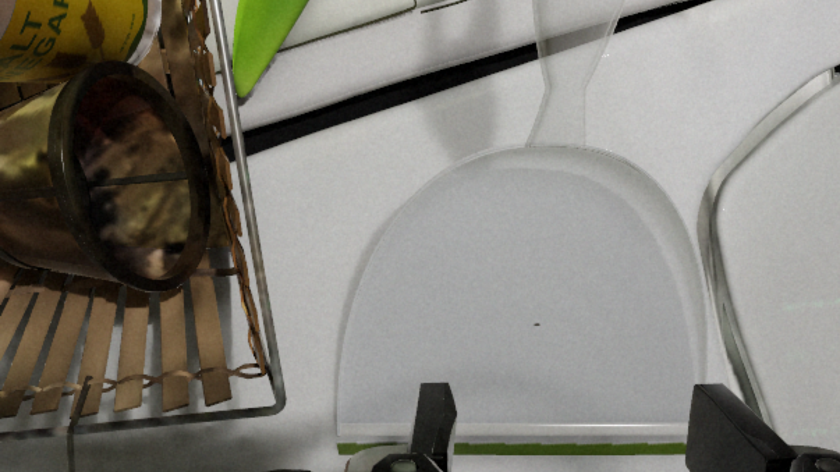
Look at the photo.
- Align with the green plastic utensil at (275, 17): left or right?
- It's left for the green plastic utensil at (275, 17).
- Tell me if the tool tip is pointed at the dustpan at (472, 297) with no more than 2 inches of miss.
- yes
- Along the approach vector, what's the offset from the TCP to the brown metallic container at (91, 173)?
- 169 millimeters or so.
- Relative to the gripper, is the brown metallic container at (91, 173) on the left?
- yes
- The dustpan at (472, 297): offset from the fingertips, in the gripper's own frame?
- Go 14 millimeters left, 30 millimeters down and 204 millimeters forward.
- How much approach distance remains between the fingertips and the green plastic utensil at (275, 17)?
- 183 millimeters.
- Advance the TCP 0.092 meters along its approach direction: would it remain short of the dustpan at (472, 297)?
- yes
